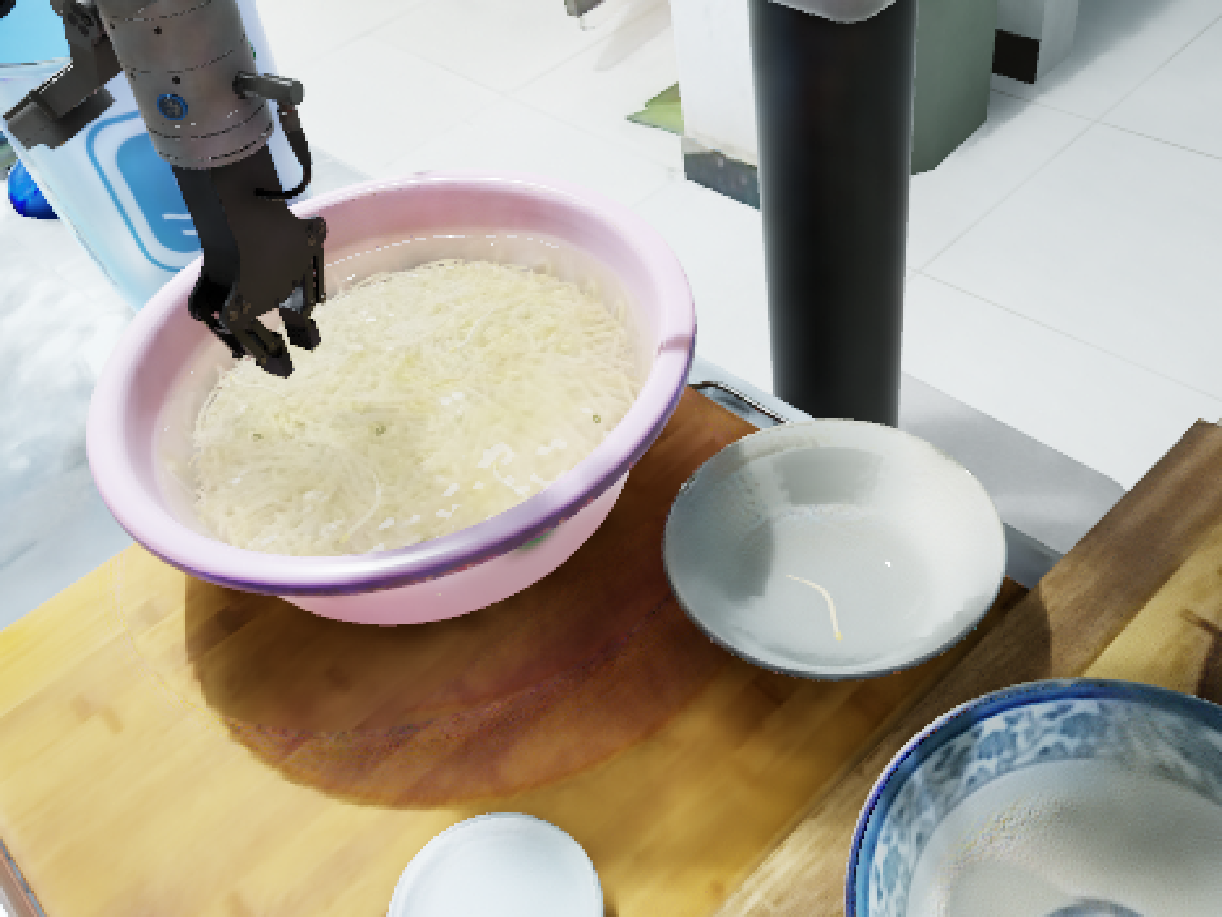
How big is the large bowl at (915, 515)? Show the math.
True size ≈ 17.2 cm
Opposite edges: (660, 549), (1007, 549)
Size in the image = 1007 - 660 = 347 px
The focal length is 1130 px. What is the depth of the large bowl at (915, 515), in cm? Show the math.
Distance from the camera = focal length · true size / size in the image = 1130 · 17.2 / 347 = 56.0 cm
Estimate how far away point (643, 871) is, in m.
0.528
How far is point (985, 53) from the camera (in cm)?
223.3
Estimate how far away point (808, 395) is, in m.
1.100
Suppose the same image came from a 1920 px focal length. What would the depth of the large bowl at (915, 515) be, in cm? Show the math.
Distance from the camera = focal length · true size / size in the image = 1920 · 17.2 / 347 = 95.2 cm
